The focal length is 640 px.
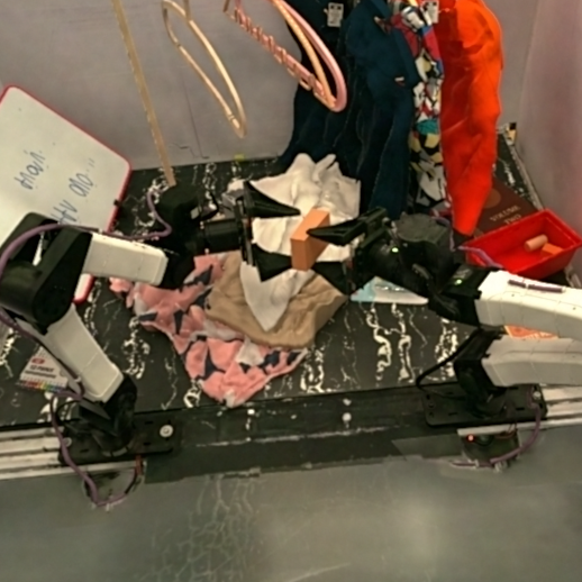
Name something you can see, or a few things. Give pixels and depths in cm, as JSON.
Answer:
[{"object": "rectangular block", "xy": [308, 245], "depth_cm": 99.9}]

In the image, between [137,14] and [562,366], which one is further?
[137,14]

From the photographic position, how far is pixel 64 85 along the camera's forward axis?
57.84 inches

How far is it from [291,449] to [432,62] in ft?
2.24

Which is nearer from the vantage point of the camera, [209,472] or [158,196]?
[209,472]

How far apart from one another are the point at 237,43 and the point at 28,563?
1.07m

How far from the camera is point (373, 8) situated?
1062mm

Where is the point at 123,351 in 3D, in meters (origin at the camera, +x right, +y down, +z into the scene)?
(-0.314, 0.113, 1.222)

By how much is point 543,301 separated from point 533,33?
2.942 feet

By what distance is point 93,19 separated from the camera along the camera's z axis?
1.36 metres

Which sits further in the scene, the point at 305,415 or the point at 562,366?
the point at 305,415

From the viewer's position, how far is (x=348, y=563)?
0.91 metres

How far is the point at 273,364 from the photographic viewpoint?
1.15 metres

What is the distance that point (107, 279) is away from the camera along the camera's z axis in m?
1.35

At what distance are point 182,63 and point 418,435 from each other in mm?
950

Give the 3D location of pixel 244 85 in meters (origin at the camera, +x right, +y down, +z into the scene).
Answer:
(-0.105, -0.468, 1.481)

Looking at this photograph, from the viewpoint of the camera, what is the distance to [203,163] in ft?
5.23

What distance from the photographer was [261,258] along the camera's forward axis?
43.44 inches
